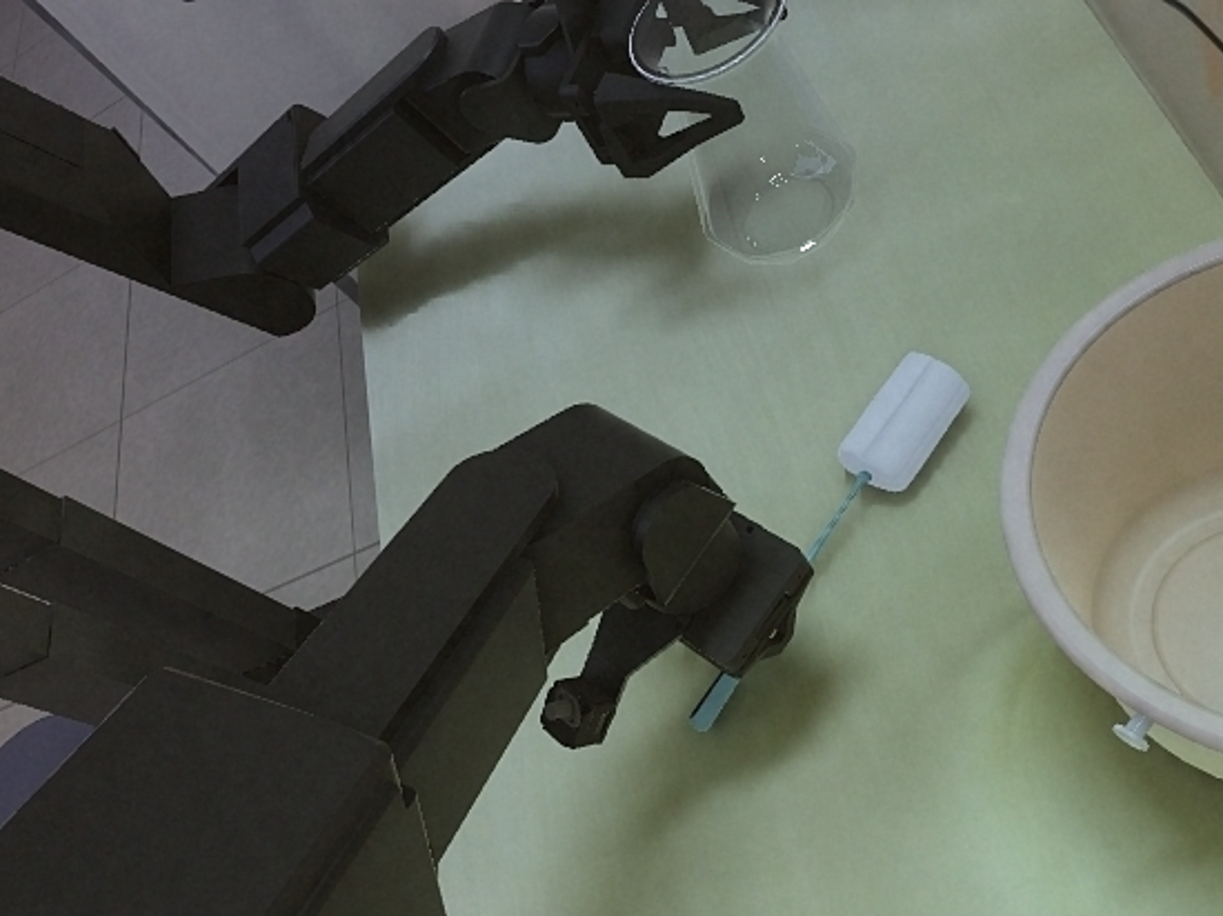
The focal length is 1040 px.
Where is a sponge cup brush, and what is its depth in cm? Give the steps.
Pixel: (917, 419)
Edge pixels: (845, 440), (907, 484)
Apparent span = sqrt((907 - 845)^2 + (484 - 440)^2) = 76 px
Physical span: about 4.4 cm
Depth = focal length * physical span / apparent span = 1040 * 4.4 / 76 = 60.2 cm
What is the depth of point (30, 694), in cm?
78.2
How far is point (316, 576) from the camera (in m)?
1.861
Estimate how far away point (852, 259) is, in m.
0.706
